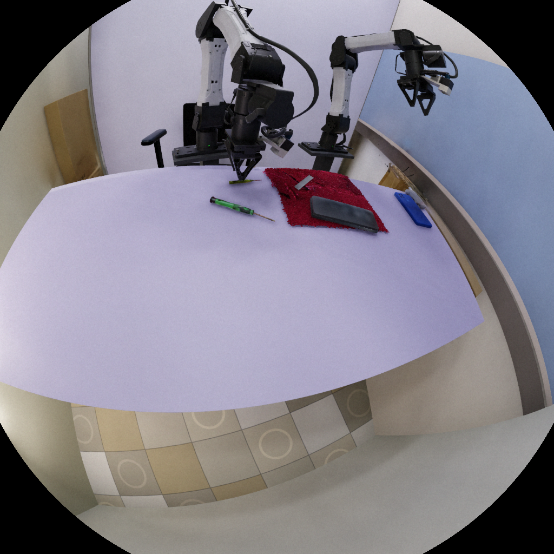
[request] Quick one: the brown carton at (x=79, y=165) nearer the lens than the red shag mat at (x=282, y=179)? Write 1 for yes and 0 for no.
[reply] 0
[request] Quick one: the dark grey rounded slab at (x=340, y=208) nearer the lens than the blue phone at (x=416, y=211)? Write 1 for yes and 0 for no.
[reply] 1
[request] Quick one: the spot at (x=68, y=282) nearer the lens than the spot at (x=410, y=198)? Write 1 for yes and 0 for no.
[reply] 1
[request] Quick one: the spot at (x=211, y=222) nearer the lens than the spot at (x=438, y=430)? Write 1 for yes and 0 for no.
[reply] 1
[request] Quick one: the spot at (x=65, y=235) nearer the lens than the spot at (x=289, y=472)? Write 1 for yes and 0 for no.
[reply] 1
